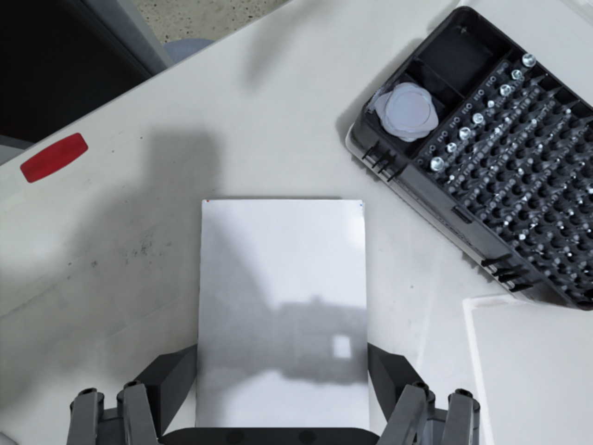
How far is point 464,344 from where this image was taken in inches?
7.19

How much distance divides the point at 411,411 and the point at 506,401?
151 mm

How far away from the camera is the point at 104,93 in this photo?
0.314 m

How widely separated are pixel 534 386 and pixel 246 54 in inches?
11.35

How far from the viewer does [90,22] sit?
0.763 ft

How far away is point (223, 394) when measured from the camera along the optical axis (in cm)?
14.7

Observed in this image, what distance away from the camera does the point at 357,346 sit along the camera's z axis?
0.490ft

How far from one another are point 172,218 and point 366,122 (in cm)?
13.5

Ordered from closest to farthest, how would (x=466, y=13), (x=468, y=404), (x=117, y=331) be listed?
1. (x=468, y=404)
2. (x=466, y=13)
3. (x=117, y=331)

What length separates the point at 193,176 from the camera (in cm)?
19.3

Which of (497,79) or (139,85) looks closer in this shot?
(497,79)

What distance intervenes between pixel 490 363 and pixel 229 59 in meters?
0.265

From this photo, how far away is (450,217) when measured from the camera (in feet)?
0.540

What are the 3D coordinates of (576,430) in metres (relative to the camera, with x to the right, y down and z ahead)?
(0.173, 0.129, 0.178)

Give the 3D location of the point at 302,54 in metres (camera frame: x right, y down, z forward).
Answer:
(0.004, -0.117, 0.201)

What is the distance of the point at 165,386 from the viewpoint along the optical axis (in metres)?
0.112

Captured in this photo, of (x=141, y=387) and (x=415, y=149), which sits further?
(x=415, y=149)
